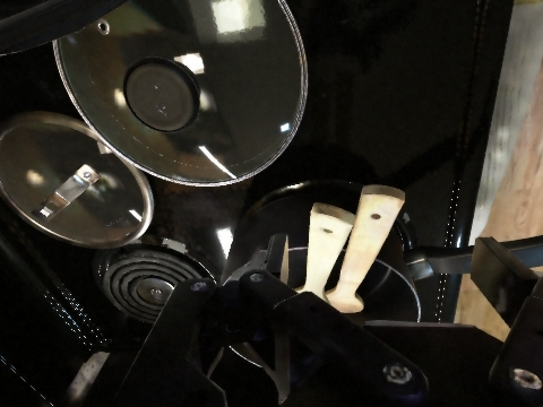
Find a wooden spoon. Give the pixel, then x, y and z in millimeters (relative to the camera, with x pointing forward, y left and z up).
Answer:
[330, 244], at (231, -42, -29)

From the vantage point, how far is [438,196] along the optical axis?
0.353 metres

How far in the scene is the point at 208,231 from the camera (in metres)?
0.416

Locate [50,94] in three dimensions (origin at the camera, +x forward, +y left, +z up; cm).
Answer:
(33.8, 21.0, 10.4)

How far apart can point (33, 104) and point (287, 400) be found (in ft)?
1.270

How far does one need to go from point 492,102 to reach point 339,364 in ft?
1.023

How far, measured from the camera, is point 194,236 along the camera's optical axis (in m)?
0.423

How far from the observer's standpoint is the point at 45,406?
0.513 meters

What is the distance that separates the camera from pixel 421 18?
263 mm

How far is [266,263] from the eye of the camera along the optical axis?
13.2 cm

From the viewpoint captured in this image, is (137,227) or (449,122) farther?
(137,227)

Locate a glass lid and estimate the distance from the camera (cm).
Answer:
(89, 204), 38.6 cm

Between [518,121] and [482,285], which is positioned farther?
[518,121]

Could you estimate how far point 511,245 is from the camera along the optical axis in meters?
0.258

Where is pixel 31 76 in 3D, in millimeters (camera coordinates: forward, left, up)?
(330, 222, 118)

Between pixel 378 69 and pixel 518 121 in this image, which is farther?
pixel 518 121

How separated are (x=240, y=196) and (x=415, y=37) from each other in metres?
0.232

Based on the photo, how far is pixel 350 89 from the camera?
0.989 ft

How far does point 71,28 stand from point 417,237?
1.263ft
